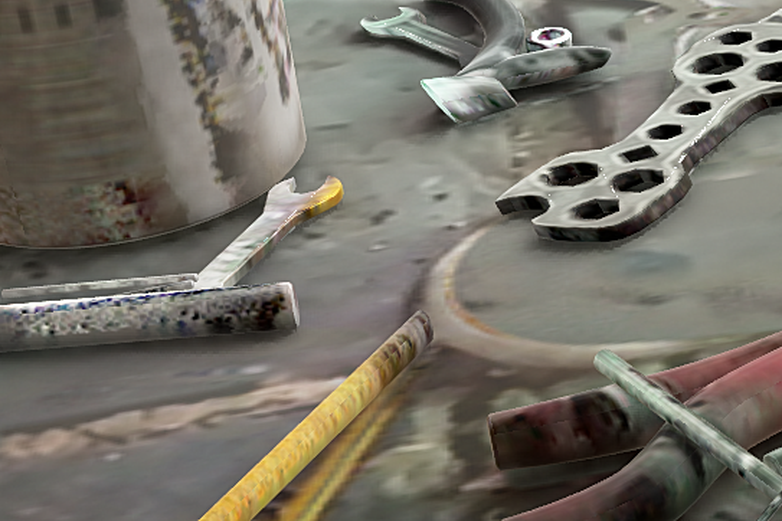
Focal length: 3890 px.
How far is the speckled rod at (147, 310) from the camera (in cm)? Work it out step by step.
Physical size ≈ 1.3 cm
Endpoints: (146, 293), (150, 340)
Apparent size = √((150 − 146)² + (340 − 293)²) = 47 px
Distance from the camera = focal length × physical size / apparent size = 3890 × 1.3 / 47 = 107.6 cm
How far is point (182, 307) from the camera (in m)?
1.03
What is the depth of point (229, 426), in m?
0.98
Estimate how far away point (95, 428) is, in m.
0.99
